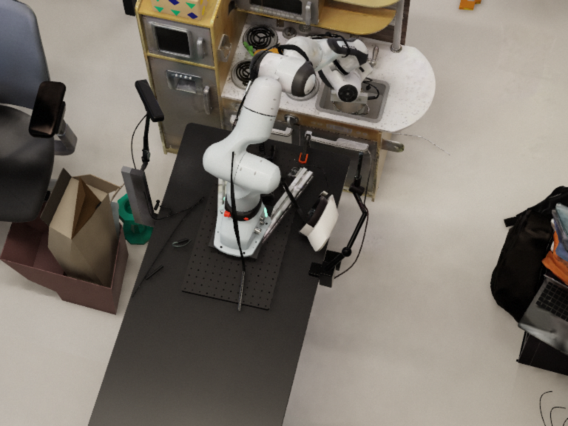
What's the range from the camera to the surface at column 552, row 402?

roughly 4.82 meters

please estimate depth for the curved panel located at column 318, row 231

roughly 4.22 meters

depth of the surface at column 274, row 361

roughly 4.17 meters

